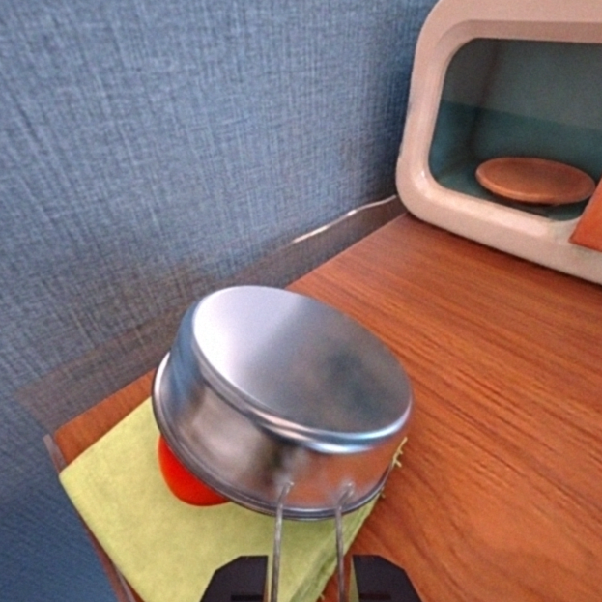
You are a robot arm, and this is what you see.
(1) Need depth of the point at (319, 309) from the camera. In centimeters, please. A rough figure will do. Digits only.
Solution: 16
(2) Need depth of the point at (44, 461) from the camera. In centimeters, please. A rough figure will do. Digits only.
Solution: 33
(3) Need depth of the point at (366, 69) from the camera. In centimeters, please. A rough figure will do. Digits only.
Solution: 28
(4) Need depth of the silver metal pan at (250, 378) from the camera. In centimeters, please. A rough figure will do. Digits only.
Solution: 10
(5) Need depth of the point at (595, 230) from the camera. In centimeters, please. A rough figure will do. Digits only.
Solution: 21
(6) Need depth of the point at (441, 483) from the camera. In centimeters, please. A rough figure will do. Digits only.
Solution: 14
